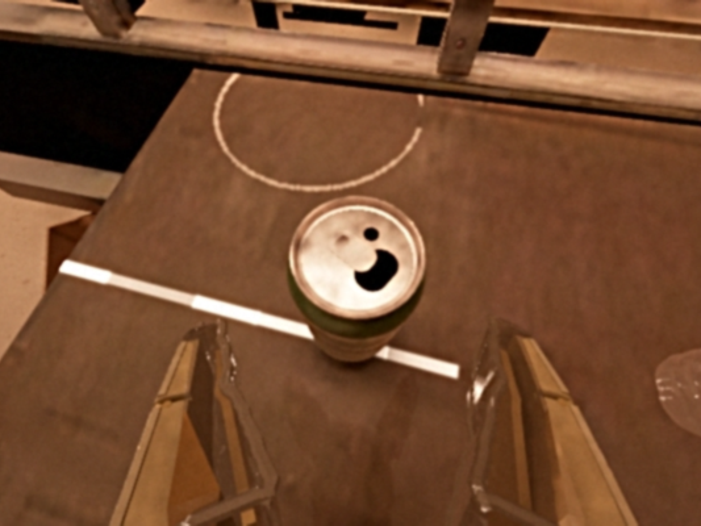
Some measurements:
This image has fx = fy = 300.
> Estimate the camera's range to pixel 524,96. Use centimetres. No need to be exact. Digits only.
42
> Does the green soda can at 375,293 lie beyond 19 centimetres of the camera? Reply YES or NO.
NO
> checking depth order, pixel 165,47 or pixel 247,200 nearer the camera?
pixel 247,200
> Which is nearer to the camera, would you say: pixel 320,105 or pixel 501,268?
pixel 501,268
